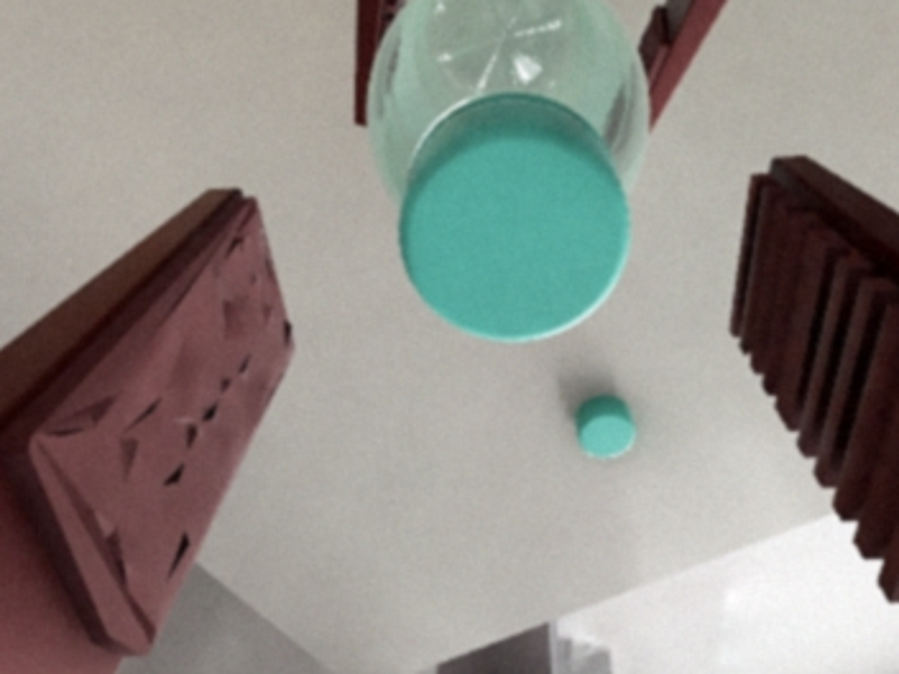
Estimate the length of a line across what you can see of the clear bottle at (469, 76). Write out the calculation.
Real size ≈ 5.2 cm
Edges: (370, 81), (643, 68)
Size in pixels = sqrt((643 - 370)^2 + (81 - 68)^2) = 273 px
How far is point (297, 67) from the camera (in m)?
0.284
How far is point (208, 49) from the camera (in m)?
0.280
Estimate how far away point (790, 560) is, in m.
1.595
